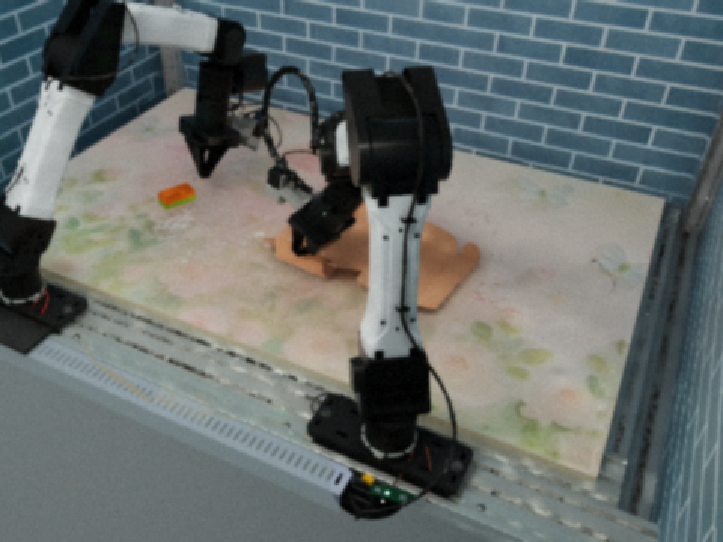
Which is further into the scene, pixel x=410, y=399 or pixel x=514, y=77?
pixel x=514, y=77
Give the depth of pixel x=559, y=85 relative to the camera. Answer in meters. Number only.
1.34
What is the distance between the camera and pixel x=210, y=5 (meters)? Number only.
1.57
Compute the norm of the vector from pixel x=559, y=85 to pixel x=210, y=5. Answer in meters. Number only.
0.78
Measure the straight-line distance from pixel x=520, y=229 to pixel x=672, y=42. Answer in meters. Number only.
0.40
